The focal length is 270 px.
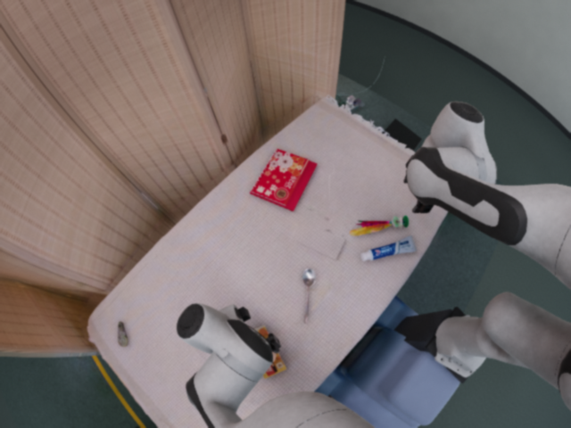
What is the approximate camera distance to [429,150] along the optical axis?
384mm

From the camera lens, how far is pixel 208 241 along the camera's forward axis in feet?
2.87

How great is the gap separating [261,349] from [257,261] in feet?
1.46

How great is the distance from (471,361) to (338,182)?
0.75m

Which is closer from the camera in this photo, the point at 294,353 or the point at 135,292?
the point at 294,353

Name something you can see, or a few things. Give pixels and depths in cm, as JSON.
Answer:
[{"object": "red desk calendar", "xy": [289, 187], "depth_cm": 92.4}, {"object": "toothpaste tube", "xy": [406, 242], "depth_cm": 81.1}, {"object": "silver metal spoon", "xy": [310, 275], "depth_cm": 80.8}]

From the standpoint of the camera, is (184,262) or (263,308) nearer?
(263,308)

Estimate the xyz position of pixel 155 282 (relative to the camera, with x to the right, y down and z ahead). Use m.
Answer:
(-0.443, 0.233, 0.823)

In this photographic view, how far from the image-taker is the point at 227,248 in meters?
0.86

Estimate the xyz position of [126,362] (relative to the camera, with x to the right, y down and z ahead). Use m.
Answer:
(-0.543, 0.507, 0.705)

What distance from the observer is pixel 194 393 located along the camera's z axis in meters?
0.35

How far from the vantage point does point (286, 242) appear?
85.8cm

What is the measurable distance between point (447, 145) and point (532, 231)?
261 millimetres

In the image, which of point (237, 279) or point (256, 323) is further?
point (237, 279)

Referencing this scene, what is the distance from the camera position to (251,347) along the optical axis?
0.39m

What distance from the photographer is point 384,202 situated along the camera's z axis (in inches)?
35.32

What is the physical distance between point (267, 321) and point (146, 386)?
1.571 feet

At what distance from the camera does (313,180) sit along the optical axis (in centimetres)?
94.8
